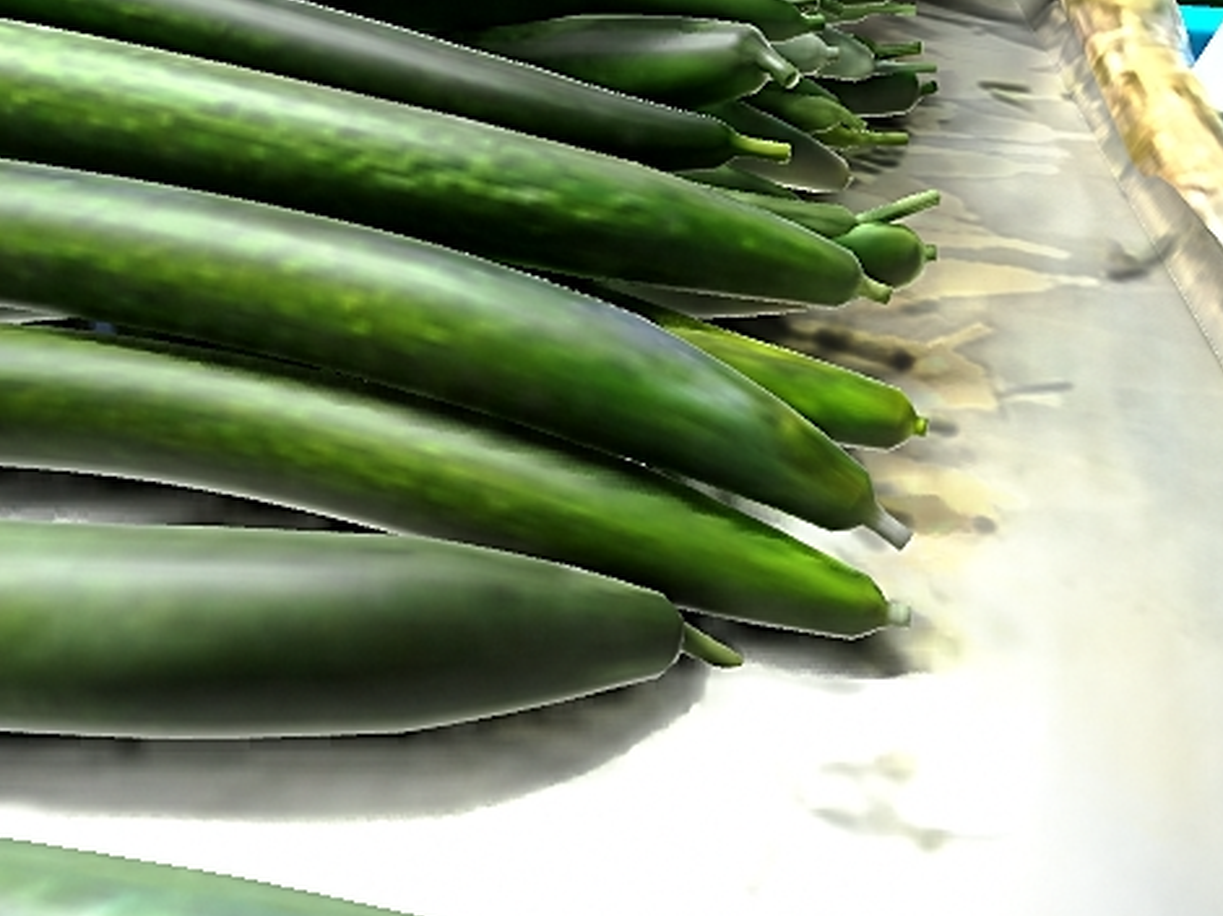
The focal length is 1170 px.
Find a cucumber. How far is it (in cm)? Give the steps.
Location: (92, 667)
Opposite edges: (223, 738), (237, 528)
Span in pixels = √((237 - 223)² + (738 - 528)²) = 210 px
Actual span ≈ 3.6 cm
Depth = focal length · actual span / span in pixels = 1170 · 3.6 / 210 = 20.1 cm
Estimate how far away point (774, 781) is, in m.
0.219
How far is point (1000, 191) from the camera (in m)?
0.437
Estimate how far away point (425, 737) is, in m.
0.220
